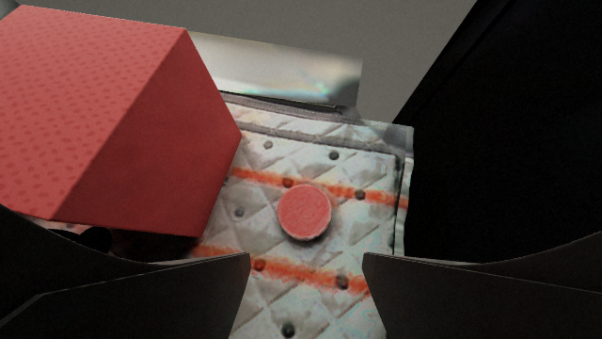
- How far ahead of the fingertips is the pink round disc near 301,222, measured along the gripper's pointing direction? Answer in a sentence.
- Only counting the approach direction, the pink round disc near 301,222 is forward of the fingertip plane by 0.041 meters.
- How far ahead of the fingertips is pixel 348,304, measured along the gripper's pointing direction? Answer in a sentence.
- Only counting the approach direction, pixel 348,304 is forward of the fingertip plane by 0.008 meters.
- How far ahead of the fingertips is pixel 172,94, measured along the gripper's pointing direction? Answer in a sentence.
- Only counting the approach direction, pixel 172,94 is forward of the fingertip plane by 0.023 meters.
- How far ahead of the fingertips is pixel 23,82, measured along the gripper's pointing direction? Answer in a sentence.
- Only counting the approach direction, pixel 23,82 is forward of the fingertip plane by 0.010 meters.
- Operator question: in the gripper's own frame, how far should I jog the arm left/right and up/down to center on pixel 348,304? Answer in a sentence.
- The in-plane displacement from the gripper axis to pixel 348,304 amounts to 0.030 meters right and 0.051 meters down.
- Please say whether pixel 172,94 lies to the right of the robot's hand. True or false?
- False.
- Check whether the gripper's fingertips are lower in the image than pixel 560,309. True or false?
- False.
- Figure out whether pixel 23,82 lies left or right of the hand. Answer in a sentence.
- To bring the tool in line with pixel 23,82, nudge it left.
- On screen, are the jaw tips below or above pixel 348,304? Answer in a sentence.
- In the picture, the jaw tips are above pixel 348,304.
